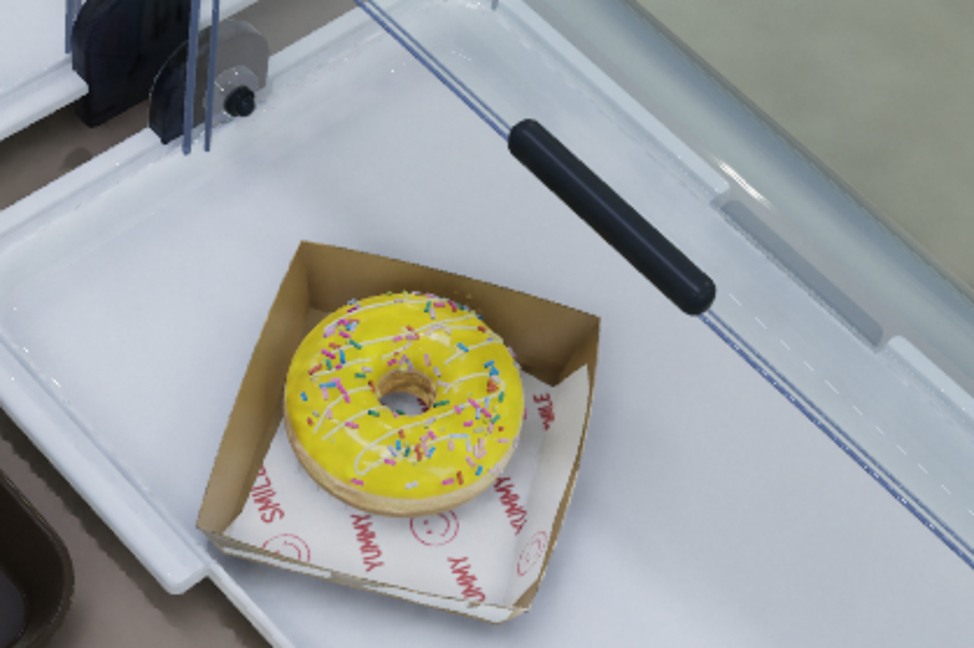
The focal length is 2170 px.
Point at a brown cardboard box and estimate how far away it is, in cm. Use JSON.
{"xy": [572, 343], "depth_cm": 90.6}
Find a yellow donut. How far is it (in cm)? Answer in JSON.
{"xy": [385, 444], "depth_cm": 83.8}
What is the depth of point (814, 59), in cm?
231.0
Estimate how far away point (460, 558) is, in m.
0.849
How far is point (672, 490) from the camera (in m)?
0.891
